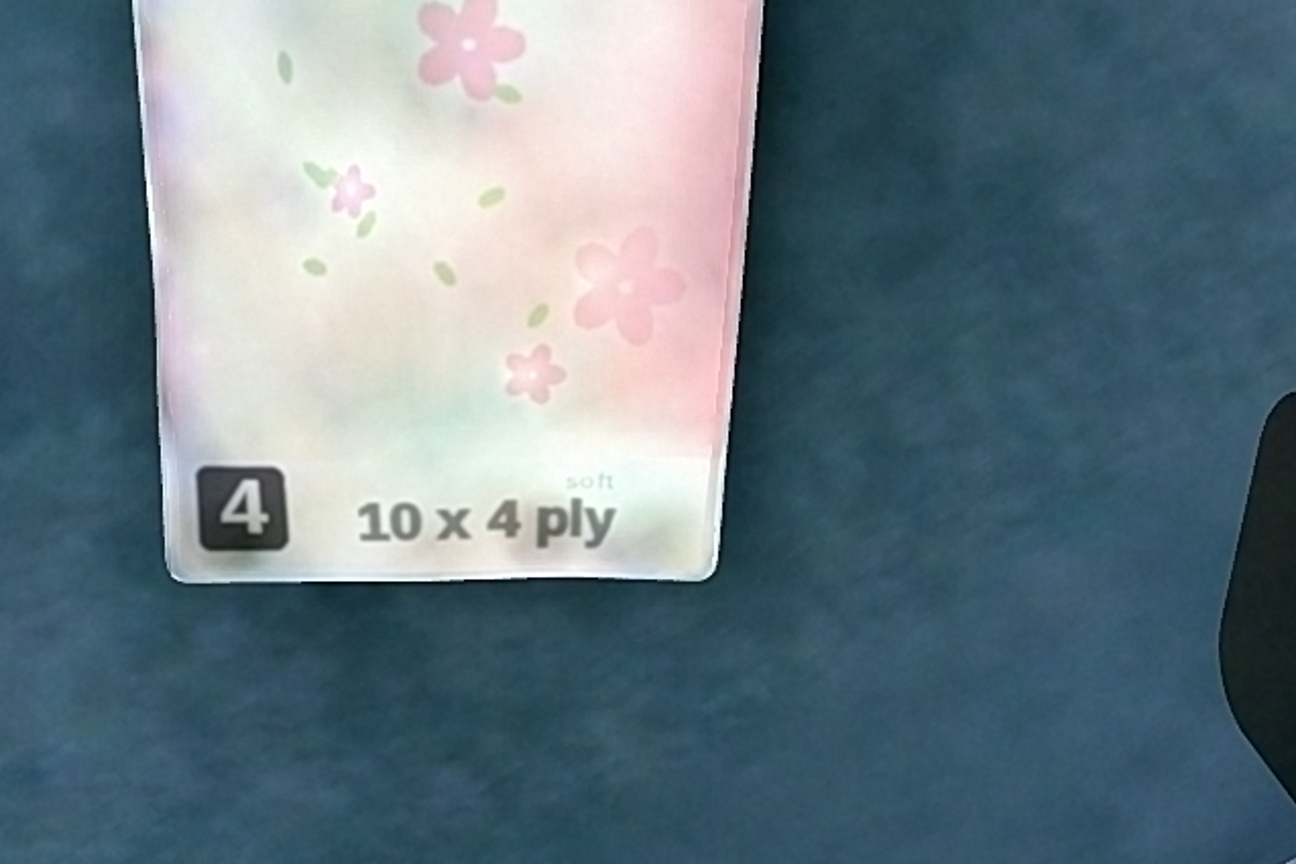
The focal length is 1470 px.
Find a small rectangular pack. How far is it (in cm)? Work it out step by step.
Position in the image: (503, 15)
Opposite edges: (144, 165), (750, 165)
Apparent size = 750 - 144 = 606 px
True size ~ 5.1 cm
Distance from the camera = focal length * true size / apparent size = 1470 * 5.1 / 606 = 12.4 cm
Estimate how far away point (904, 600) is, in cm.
16.7
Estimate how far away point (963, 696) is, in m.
0.17
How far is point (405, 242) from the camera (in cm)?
12.4
